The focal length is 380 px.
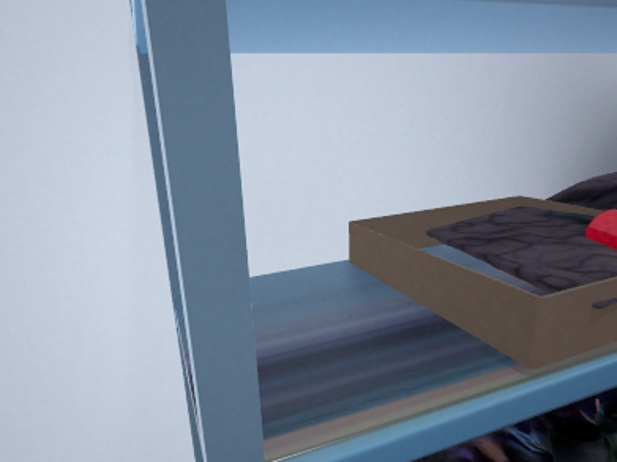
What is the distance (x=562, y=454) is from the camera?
52.7 centimetres

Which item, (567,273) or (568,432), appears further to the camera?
(568,432)

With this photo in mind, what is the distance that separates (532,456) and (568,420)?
0.338 feet

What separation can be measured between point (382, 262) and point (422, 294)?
7.3cm

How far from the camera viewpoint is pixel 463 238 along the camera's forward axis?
0.499m

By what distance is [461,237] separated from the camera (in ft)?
1.659

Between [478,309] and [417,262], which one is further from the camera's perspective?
[417,262]

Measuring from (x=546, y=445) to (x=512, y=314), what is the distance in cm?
53.6

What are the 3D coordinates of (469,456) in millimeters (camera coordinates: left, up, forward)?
(-241, -336, 584)

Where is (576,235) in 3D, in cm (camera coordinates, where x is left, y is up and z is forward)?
(-33.1, -0.6, 49.6)

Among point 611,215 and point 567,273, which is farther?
point 611,215

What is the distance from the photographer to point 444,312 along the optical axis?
39.3 cm

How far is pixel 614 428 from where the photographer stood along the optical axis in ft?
1.800

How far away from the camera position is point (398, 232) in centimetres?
58.5

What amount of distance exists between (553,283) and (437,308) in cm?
10.1

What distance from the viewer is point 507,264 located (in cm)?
40.9

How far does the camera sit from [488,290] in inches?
13.36
